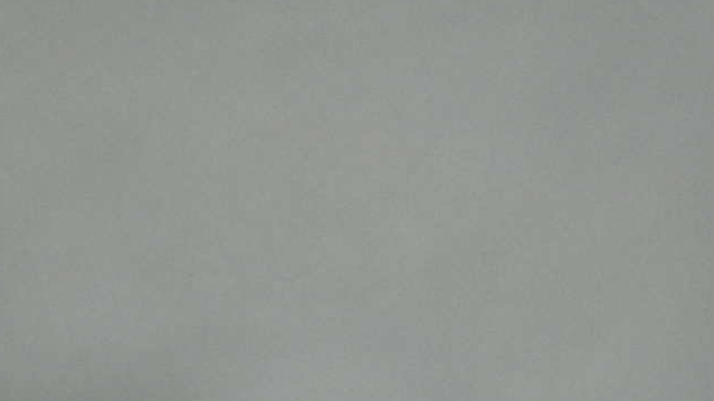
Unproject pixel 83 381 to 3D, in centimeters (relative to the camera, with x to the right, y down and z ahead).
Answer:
(-6.0, 3.9, 27.6)

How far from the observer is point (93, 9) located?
0.258 metres

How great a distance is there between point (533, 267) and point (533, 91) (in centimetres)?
4.6

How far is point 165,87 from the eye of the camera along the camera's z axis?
0.883ft

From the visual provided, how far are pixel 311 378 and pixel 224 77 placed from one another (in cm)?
7.6

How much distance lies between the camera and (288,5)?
27.8 cm

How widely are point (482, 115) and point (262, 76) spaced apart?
0.059m

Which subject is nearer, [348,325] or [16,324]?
[16,324]

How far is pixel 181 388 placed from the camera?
287 millimetres

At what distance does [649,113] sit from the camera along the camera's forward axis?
0.332 metres

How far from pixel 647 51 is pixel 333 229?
0.096 metres

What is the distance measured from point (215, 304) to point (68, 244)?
0.123 ft

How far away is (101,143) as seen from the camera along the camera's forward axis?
265 millimetres

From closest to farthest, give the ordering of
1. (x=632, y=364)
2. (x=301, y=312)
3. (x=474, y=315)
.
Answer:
(x=301, y=312) < (x=474, y=315) < (x=632, y=364)

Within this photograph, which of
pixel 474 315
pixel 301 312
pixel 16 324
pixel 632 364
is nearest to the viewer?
pixel 16 324

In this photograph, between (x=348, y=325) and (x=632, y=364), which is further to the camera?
(x=632, y=364)

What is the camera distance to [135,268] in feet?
0.904

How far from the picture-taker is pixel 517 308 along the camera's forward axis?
1.073 ft

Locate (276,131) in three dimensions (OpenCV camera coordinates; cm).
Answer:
(-1.8, -1.5, 28.4)

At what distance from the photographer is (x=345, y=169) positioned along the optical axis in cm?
29.4

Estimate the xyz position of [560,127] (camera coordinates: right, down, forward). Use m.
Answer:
(0.051, -0.018, 0.320)

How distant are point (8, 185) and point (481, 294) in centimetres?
12.3

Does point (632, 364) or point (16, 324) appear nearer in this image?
point (16, 324)
